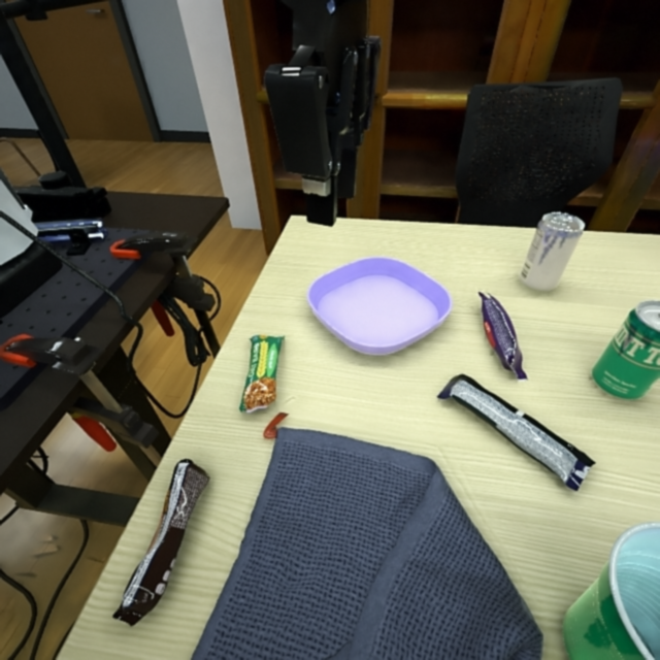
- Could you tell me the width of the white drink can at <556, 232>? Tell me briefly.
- The white drink can at <556, 232>: about 0.058 meters.
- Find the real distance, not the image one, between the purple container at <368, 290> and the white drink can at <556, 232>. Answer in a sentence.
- It's about 0.269 meters.
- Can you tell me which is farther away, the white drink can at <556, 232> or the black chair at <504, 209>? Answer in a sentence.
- That would be the black chair.
